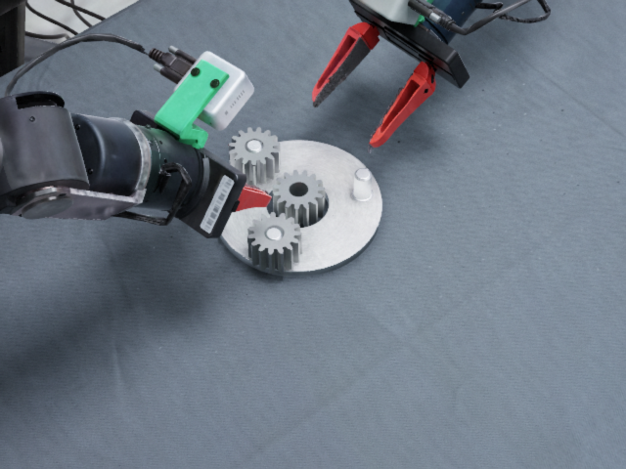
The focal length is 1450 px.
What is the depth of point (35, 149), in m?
0.890
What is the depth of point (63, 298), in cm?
113.3
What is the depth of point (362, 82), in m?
1.274
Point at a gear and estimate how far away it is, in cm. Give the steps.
Location: (279, 256)
Endpoints: (274, 212), (274, 271)
Span in pixels = 271 − 212 = 59 px
Real span ≈ 4.6 cm
Distance = focal length × real span / span in pixels = 1450 × 4.6 / 59 = 113.1 cm
